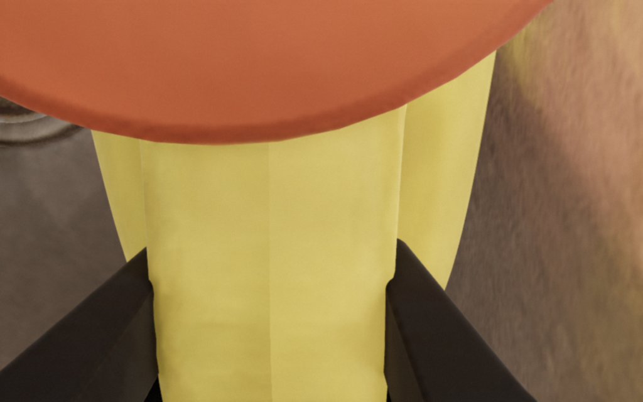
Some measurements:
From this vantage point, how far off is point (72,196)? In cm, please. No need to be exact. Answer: roughly 35 centimeters
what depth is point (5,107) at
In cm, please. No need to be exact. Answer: roughly 33 centimeters
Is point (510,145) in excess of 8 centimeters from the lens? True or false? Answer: true
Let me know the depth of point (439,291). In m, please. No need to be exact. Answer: roughly 0.06 meters
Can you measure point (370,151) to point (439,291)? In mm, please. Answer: roughly 14 millimeters
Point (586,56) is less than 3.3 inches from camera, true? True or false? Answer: false
